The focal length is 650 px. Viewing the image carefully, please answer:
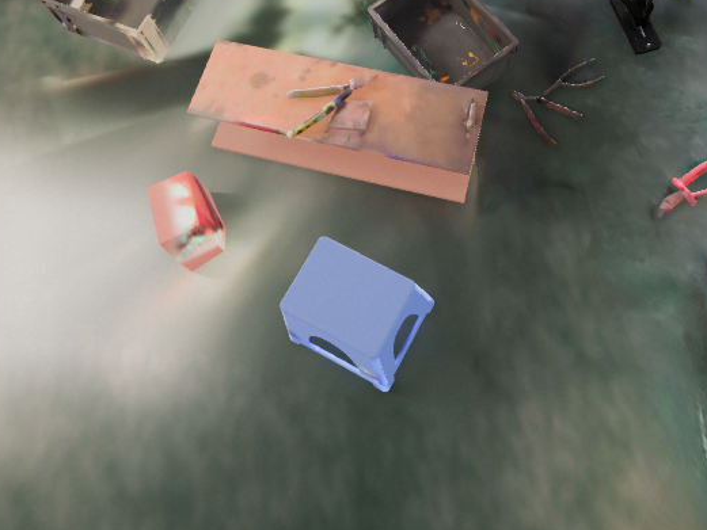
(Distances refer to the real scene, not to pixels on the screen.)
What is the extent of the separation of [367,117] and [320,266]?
15.18 inches

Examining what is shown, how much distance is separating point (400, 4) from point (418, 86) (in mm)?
354

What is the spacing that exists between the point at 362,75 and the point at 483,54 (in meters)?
0.410

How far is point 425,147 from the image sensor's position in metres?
1.454

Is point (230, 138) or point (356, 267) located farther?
point (230, 138)

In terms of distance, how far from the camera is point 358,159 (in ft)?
5.437

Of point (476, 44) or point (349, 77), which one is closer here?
point (349, 77)

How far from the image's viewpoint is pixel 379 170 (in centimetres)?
164.1

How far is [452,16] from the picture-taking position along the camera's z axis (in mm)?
1748

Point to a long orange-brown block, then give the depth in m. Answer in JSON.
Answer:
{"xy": [411, 133], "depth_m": 1.468}

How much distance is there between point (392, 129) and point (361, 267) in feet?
1.186

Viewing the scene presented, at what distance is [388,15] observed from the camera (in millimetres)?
1718

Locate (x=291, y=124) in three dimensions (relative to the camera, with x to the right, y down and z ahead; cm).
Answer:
(-14.7, -33.3, 151.7)

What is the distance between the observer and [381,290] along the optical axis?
1306 millimetres

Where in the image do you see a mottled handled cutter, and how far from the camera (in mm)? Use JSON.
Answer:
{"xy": [364, 76], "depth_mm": 1492}

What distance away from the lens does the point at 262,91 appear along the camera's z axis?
1.552m

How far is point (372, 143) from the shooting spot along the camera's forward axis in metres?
1.475

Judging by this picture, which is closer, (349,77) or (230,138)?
(349,77)

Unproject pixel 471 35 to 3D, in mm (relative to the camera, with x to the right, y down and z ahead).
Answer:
(324, -631, 1723)

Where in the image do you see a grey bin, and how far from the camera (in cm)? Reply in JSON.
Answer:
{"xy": [394, 22], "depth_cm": 175.6}
